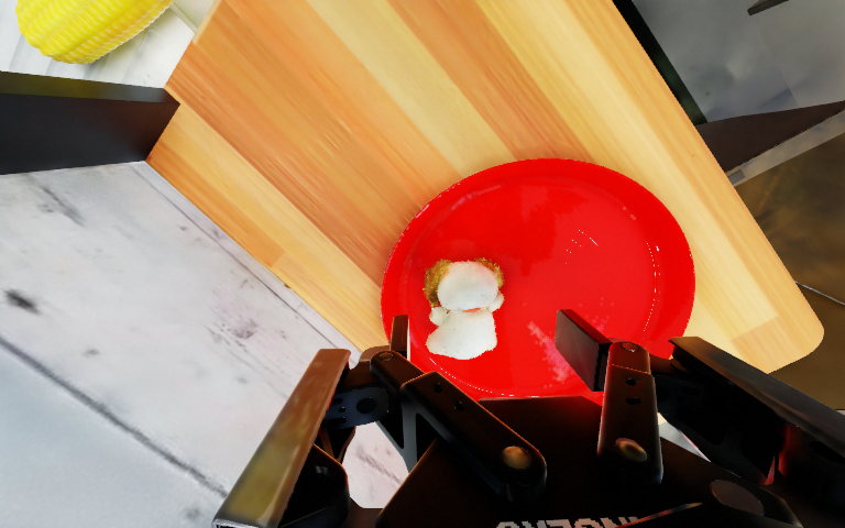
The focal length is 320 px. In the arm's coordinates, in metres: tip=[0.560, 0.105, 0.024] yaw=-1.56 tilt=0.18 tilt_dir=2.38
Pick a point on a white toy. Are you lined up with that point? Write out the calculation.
White toy: at (471, 285)
Where the gripper would land: (477, 310)
Offset right in the picture ≈ -0.004 m
Offset up in the picture ≈ 0.017 m
Picture right, in the arm's axes = (cos(yaw), sin(yaw)) = (cos(-1.56), sin(-1.56)) = (0.011, -1.000)
Picture up, in the arm's axes = (-sin(yaw), cos(yaw)) = (1.000, 0.011)
Move = offset right × picture right + offset up × picture up = -0.004 × (0.011, -1.000) + 0.017 × (1.000, 0.011) = (0.017, 0.004) m
Goal = tip + move = (0.560, 0.105) + (0.017, 0.004) = (0.577, 0.109) m
Length of the move = √(0.017² + 0.004²) = 0.017 m
Lined up (within 0.02 m)? 0.017 < 0.02, so yes
